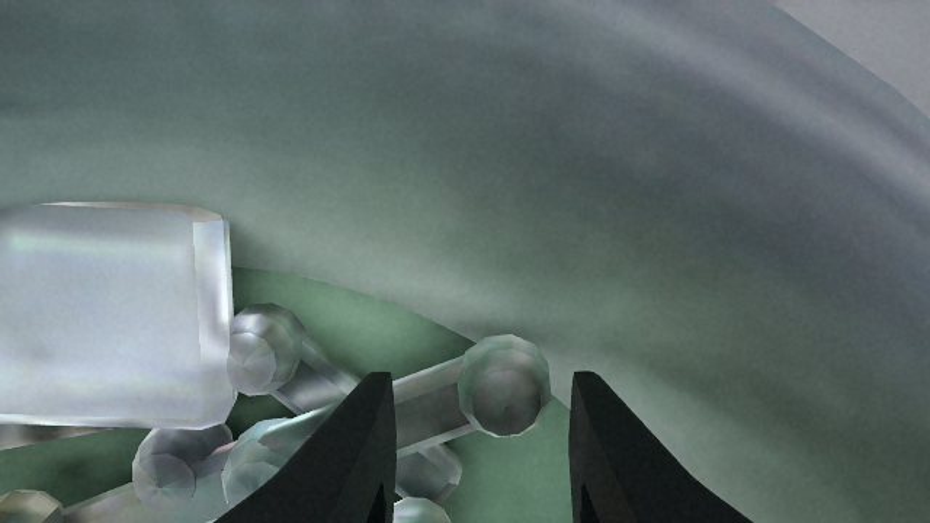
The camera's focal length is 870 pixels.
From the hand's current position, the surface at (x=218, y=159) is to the left.
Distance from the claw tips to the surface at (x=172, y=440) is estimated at 5.4 centimeters.
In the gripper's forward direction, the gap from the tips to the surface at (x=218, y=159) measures 1.1 centimeters.
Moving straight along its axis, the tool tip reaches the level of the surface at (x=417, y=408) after 0.9 centimeters.
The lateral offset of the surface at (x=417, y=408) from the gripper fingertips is 1.0 centimeters to the left.
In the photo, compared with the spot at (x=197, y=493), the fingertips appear higher.
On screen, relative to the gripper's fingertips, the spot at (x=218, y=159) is higher.
